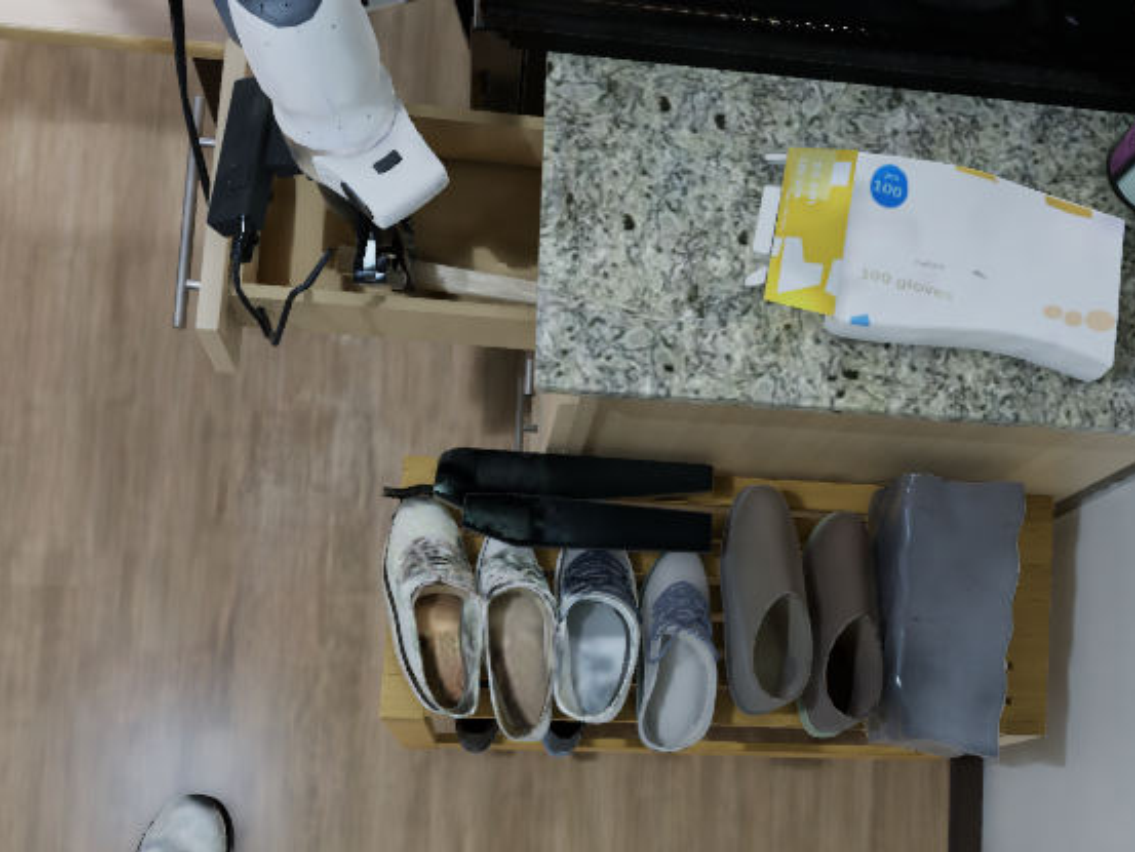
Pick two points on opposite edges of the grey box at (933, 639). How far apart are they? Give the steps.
Real size: about 27.6 cm
Edges: (923, 753), (949, 480)
Size in pixels = sqrt((949 - 923)^2 + (753 - 480)^2) = 274 px
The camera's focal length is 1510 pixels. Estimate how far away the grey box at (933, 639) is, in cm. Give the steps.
Distance = focal length * real size / size in pixels = 1510 * 27.6 / 274 = 152.1 cm
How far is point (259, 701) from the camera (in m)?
1.953
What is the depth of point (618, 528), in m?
1.522
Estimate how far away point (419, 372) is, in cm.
205.0
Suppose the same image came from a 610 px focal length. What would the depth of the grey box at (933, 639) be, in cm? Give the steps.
Distance = focal length * real size / size in pixels = 610 * 27.6 / 274 = 61.4 cm
